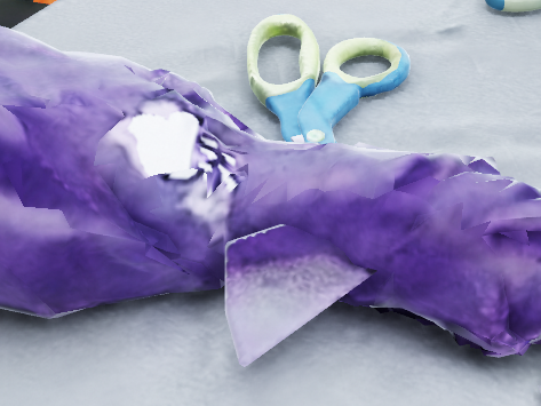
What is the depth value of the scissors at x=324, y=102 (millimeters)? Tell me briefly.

Somewhere near 422 mm.

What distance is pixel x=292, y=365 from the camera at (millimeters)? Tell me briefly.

About 310 mm from the camera.

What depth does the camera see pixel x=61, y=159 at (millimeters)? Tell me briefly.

Its depth is about 301 mm.

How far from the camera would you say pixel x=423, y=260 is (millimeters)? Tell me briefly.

Somewhere near 293 mm.

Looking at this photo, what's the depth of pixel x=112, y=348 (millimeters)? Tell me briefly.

Maybe 321 mm.

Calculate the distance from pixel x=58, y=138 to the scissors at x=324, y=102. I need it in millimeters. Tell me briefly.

Approximately 157 mm.

